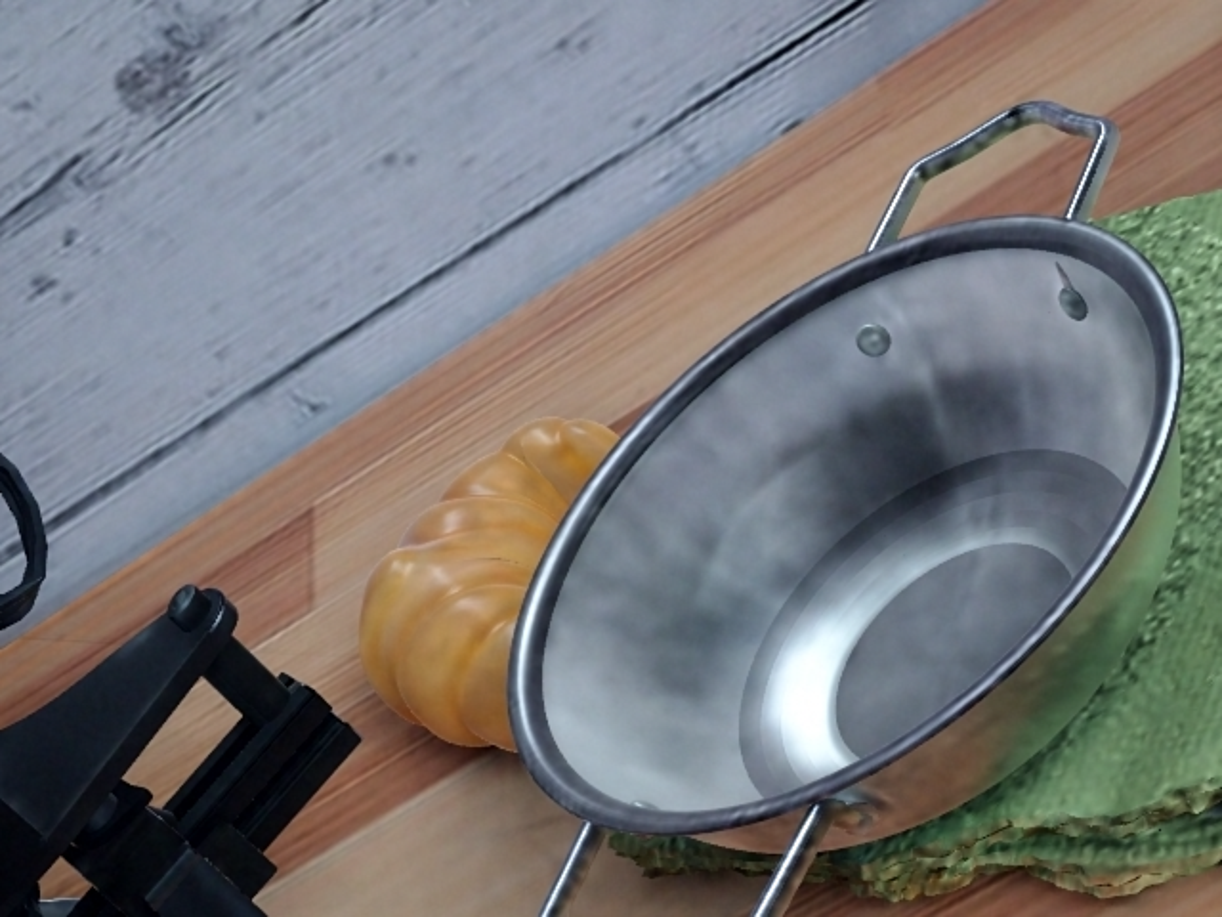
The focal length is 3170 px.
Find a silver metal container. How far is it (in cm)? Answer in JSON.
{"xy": [806, 621], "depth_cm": 42.1}
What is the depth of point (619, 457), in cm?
42.4
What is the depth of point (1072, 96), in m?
0.49
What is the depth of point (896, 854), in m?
0.39
